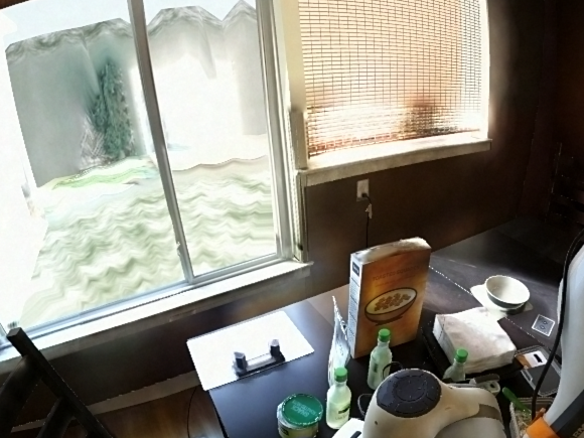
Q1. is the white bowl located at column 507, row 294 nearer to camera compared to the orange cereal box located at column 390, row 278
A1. No.

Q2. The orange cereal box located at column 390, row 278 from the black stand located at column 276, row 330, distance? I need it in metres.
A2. About 0.37 meters.

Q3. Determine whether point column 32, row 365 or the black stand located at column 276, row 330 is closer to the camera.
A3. Point column 32, row 365.

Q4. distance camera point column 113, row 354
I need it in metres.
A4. About 1.41 meters.

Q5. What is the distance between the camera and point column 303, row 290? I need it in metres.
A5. About 1.83 meters.

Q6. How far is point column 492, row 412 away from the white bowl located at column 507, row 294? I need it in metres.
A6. About 0.88 meters.

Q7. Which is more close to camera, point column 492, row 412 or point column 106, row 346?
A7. Point column 492, row 412.

